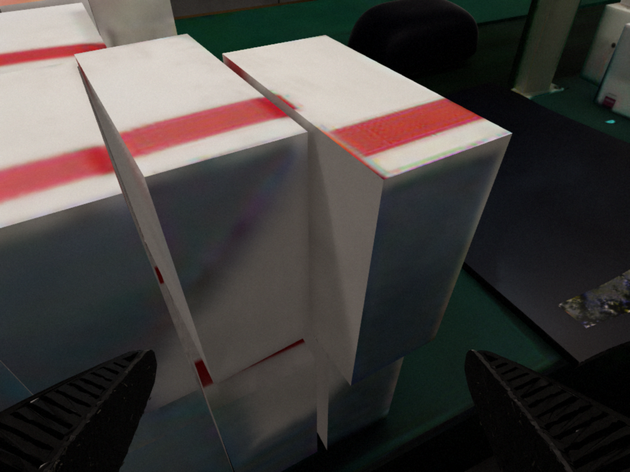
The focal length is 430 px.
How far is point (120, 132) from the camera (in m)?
0.161
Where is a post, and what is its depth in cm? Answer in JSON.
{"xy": [552, 31], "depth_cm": 71.8}
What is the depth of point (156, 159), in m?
0.147
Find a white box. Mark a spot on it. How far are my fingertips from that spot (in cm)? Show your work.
Where the fingertips would meet: pixel (311, 322), depth ≈ 14.7 cm
White box: pixel (193, 162), depth ≈ 14.6 cm
Forward = object depth - fingertip depth = 14.6 - 14.7 = -0.1 cm
Right of the fingertips ≈ -4.0 cm
Down from the fingertips ≈ -5.5 cm
Total distance = sqrt(forward^2 + right^2 + down^2) = sqrt((-0.1)^2 + (-4.0)^2 + (-5.5)^2) = 6.8 cm
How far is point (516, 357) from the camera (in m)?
0.392
